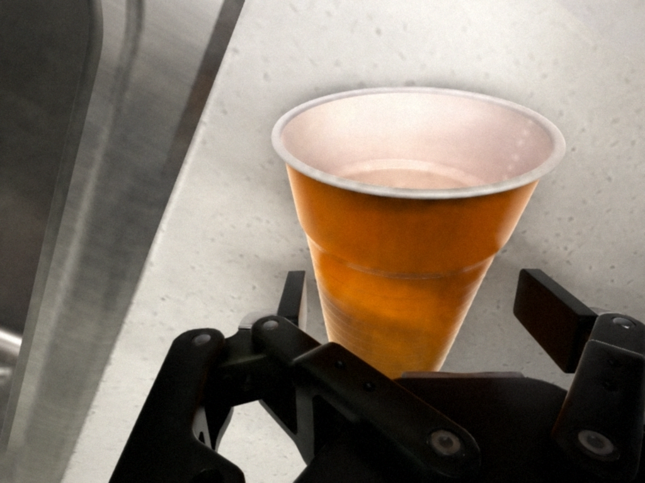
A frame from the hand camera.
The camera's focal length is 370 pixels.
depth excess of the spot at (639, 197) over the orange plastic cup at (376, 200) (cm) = 9
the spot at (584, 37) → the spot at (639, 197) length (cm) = 9
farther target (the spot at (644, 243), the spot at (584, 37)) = spot at (644, 243)
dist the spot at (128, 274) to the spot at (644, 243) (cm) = 28
